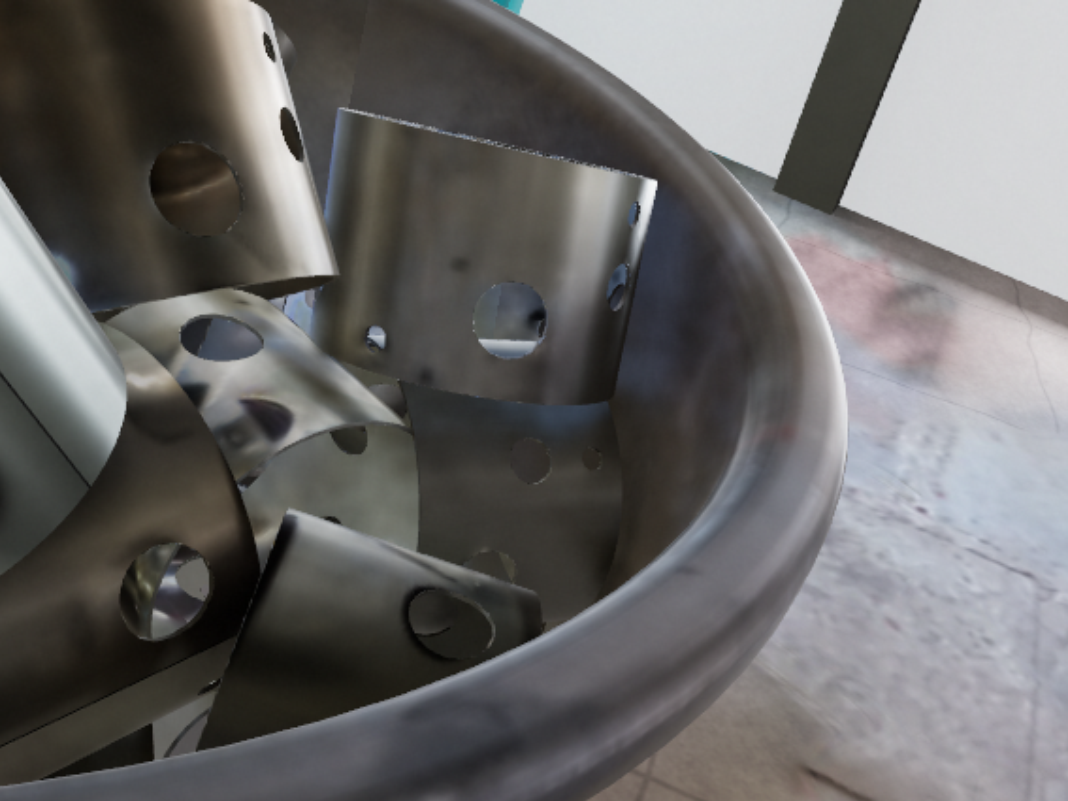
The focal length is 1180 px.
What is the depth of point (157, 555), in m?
0.32
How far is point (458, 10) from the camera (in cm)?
45.1
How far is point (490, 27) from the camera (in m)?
0.45
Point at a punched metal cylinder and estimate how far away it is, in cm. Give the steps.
Location: (447, 285)
Endpoints: (447, 391), (498, 143)
Span in pixels = sqrt((498 - 447)^2 + (391 - 143)^2) = 253 px
True span ≈ 7.3 cm
Distance from the camera = focal length * true span / span in pixels = 1180 * 7.3 / 253 = 34.0 cm
